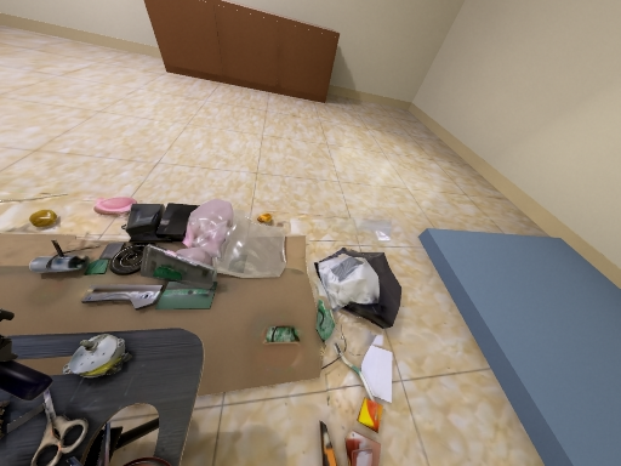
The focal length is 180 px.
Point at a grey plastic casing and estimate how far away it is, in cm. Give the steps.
Location: (153, 263)
Opposite edges: (142, 259), (217, 273)
Span in pixels = sqrt((217 - 142)^2 + (273 - 259)^2) = 76 px
Real span ≈ 23.8 cm
Depth = focal length * real span / span in pixels = 180 * 23.8 / 76 = 56.4 cm
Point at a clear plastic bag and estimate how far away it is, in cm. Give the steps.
Location: (240, 255)
Opposite edges: (225, 239), (286, 265)
Span in pixels = sqrt((286 - 225)^2 + (265 - 239)^2) = 66 px
Real span ≈ 24.1 cm
Depth = focal length * real span / span in pixels = 180 * 24.1 / 66 = 65.7 cm
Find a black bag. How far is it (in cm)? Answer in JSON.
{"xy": [381, 312], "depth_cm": 61.4}
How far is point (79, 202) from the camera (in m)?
0.714
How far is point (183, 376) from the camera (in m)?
0.272
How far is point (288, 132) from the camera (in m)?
1.434
